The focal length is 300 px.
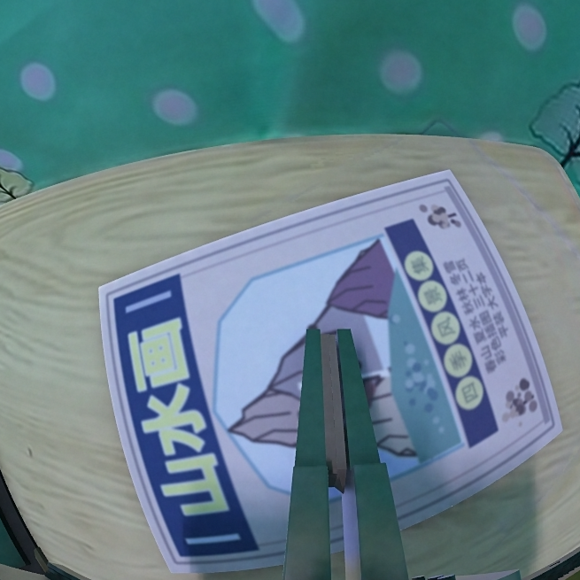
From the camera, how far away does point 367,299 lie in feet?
0.422

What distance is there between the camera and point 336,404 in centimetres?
6.8

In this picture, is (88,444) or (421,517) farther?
(88,444)

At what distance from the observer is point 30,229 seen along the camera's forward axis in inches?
6.58

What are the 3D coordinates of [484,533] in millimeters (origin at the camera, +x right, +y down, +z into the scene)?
(89, 119, 89)

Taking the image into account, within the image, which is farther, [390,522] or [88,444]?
[88,444]

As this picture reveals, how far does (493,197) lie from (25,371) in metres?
0.306

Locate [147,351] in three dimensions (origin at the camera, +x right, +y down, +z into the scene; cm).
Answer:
(-6.6, 2.9, 12.8)

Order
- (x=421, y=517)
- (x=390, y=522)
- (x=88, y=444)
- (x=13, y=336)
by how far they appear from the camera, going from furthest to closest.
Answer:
(x=13, y=336)
(x=88, y=444)
(x=421, y=517)
(x=390, y=522)

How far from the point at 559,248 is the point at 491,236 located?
55 mm

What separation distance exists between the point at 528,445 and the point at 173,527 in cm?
16.6

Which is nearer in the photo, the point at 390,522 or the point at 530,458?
the point at 390,522

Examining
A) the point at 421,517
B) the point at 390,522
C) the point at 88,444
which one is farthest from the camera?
the point at 88,444

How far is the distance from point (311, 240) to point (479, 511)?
0.156 m

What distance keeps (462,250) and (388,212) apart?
43 mm

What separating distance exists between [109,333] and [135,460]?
0.205 ft

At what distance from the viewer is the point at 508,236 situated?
13.7 cm

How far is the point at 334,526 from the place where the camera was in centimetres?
9.8

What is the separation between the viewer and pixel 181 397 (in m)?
0.120

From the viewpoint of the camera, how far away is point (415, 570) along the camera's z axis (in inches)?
3.46

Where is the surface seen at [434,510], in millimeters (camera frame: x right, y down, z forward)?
(59, 96, 95)

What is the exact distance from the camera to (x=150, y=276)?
14.0cm

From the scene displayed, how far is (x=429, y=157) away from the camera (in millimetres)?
159
